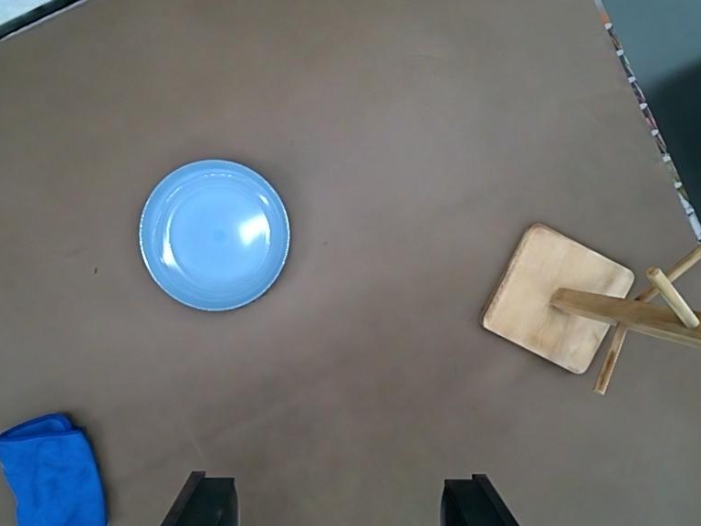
What's the distance from my viewpoint to the spot at pixel <98, 272> (inches)? Format: JSON
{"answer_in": 21.3}
what is distance between the spot at pixel <398, 173> and the blue cloth @ <47, 462>
[inches] Format: JSON
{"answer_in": 24.0}
What depth does the camera see the spot at pixel <583, 194> at (inches)? Format: JSON
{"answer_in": 22.7}
Q: distance between the spot at pixel <435, 187> and the light wooden mug rack @ <549, 318> (inches)? Format: JSON
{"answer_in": 9.3}
Using depth, how far is the spot at pixel <598, 30> from the spot at pixel <583, 194> (inches)? Format: JSON
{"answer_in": 8.8}
Can you tell how far the light wooden mug rack @ <549, 318> is from the camera (inches)? Format: JSON
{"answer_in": 22.3}
